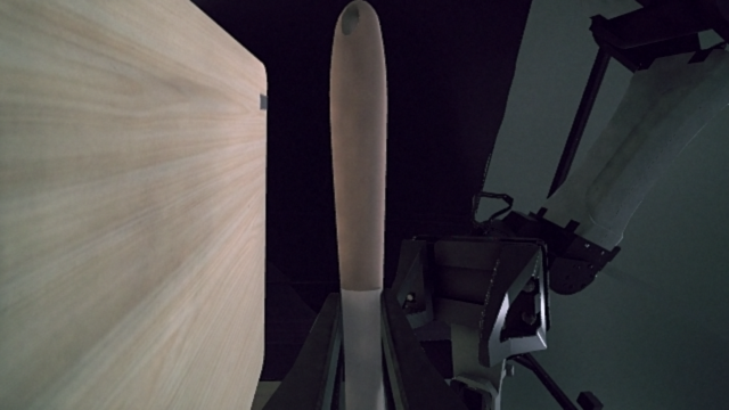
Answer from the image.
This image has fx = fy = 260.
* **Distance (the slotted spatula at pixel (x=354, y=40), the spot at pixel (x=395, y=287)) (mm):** 140
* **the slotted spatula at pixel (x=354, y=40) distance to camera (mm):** 99
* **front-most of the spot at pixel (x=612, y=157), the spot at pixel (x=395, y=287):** spot at pixel (x=395, y=287)
